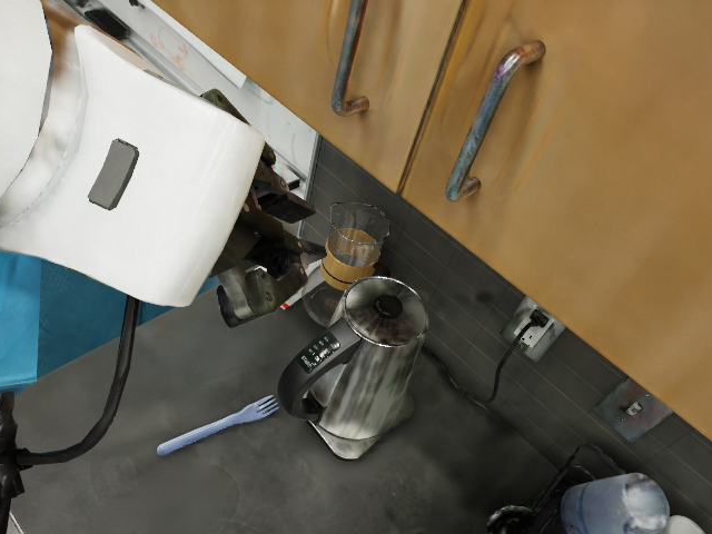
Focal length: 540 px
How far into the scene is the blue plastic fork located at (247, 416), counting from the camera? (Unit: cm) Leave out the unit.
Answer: 81.2
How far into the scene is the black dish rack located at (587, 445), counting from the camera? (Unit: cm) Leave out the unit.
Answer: 75.9
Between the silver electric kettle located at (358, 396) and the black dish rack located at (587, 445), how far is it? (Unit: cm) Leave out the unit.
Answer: 33.7
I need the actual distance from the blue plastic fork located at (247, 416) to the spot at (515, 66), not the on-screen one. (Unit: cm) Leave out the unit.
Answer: 66.9
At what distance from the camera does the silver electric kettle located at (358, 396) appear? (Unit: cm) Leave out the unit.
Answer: 72.8
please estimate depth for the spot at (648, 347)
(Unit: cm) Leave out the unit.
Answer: 32.9
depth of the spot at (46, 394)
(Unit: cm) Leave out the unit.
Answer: 77.7
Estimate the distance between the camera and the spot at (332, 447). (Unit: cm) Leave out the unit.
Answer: 79.3
